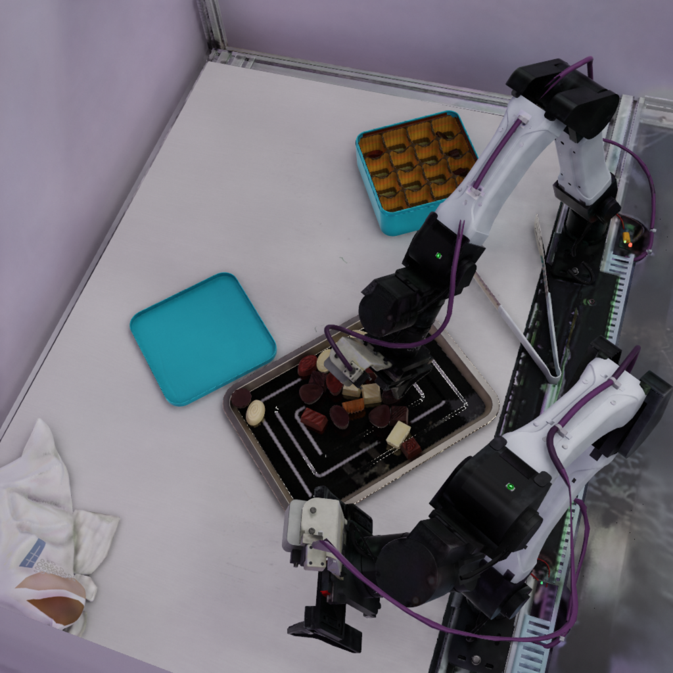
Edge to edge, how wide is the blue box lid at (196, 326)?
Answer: about 0.19 meters
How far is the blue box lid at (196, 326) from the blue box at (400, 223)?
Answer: about 0.37 meters
